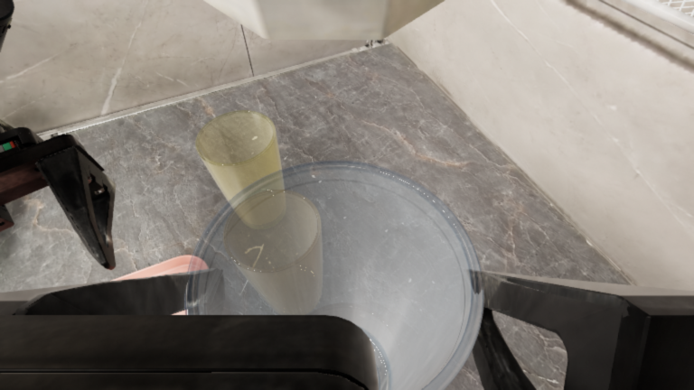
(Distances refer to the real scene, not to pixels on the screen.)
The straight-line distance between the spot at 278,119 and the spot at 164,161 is 0.19 metres.
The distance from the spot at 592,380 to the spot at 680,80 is 0.40 metres.
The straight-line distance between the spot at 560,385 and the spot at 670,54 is 0.33 metres.
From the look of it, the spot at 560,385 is 0.36 metres from the camera.
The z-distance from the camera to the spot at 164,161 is 0.57 metres.
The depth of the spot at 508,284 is 0.09 metres.
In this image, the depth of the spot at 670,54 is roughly 0.33 metres.
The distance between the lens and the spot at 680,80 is 0.33 metres.
